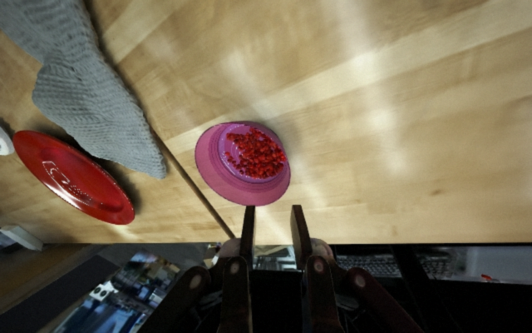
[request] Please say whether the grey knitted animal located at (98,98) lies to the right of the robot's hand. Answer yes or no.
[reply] no
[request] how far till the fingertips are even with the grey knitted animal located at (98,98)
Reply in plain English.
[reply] Roughly 146 mm ahead of the tips.
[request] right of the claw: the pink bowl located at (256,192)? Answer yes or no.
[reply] no
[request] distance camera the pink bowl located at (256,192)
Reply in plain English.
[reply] 230 mm from the camera.
